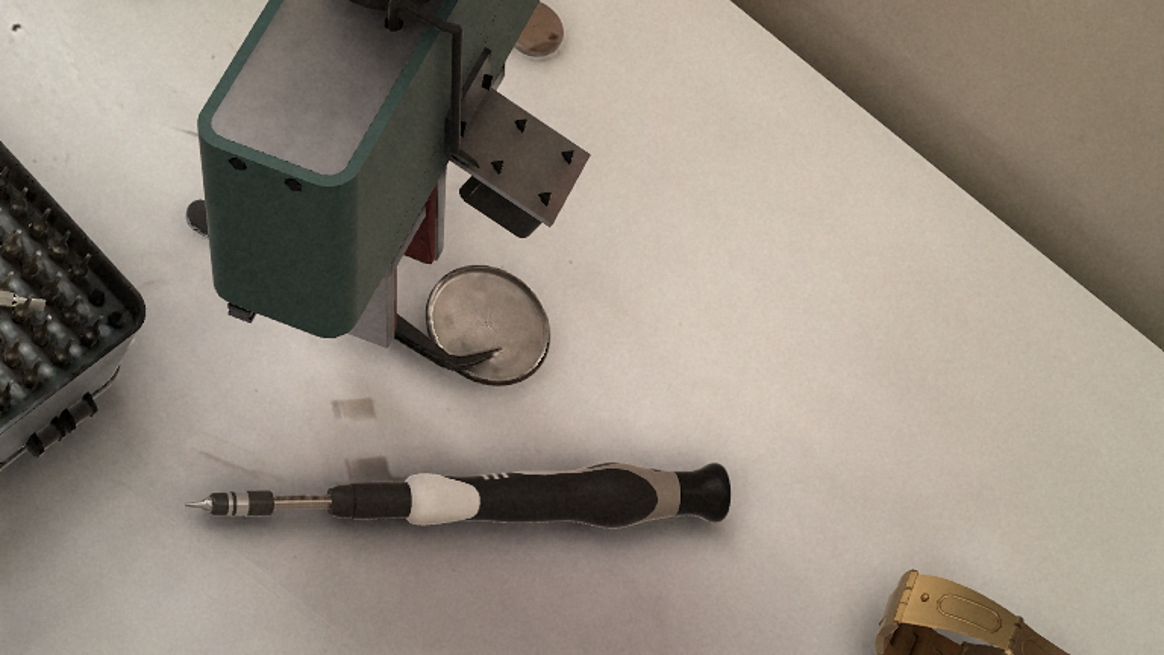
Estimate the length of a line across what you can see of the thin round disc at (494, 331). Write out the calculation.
Physical size ≈ 4.0 cm
Opposite edges: (449, 273), (530, 377)
Size in the image = √((530 − 449)² + (377 − 273)²) = 132 px
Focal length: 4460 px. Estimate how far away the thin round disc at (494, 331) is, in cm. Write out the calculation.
Distance from the camera = focal length × physical size / size in the image = 4460 × 4.0 / 132 = 135.2 cm
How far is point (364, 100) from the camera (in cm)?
117.4
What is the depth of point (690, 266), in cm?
139.2
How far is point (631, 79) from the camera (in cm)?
141.4
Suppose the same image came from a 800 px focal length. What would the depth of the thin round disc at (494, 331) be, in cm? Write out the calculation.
Distance from the camera = focal length × physical size / size in the image = 800 × 4.0 / 132 = 24.2 cm
